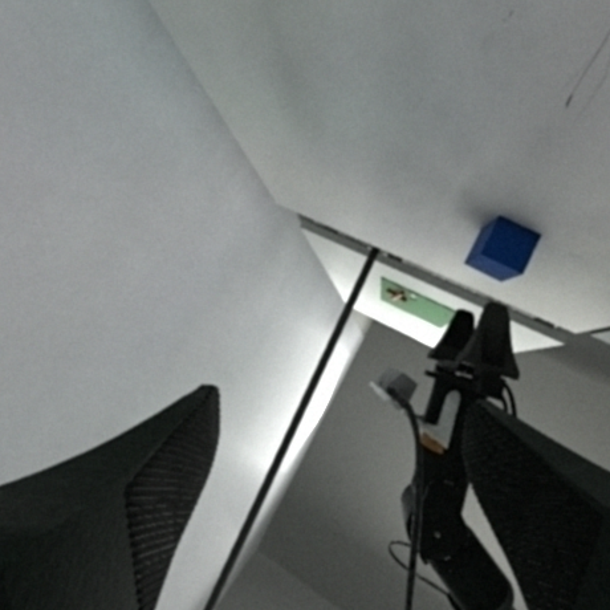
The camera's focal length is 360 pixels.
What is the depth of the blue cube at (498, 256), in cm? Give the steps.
True size ≈ 6.9 cm
Edge pixels: (489, 276), (516, 222)
Size in the image = √((516 − 489)² + (276 − 222)²) = 60 px
Depth = focal length × true size / size in the image = 360 × 6.9 / 60 = 41.4 cm
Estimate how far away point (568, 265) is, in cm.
41.6
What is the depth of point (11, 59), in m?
0.274
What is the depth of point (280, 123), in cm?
43.9
